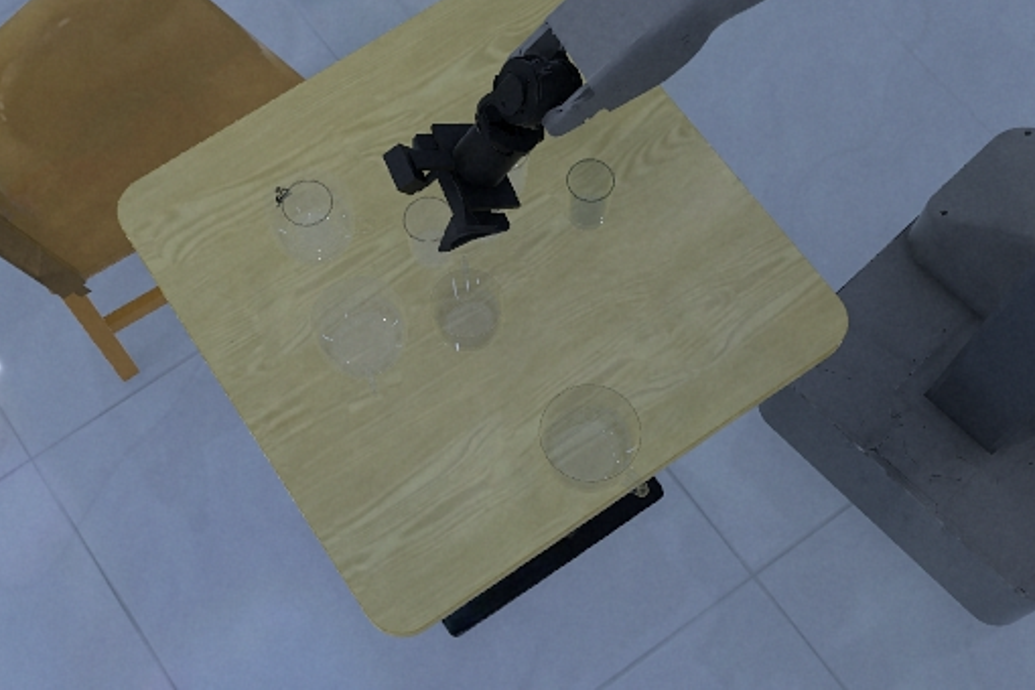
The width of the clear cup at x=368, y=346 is 0.1 metres.
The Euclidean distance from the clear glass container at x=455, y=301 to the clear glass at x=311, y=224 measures 0.2 metres.
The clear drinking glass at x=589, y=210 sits 1.5 metres from the camera.
